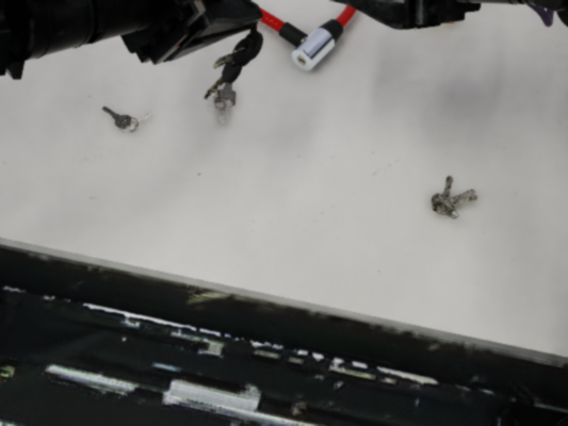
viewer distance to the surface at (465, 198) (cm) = 79.7
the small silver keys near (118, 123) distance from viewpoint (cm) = 83.7
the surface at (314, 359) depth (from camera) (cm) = 70.6
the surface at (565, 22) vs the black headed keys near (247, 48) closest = surface at (565, 22)
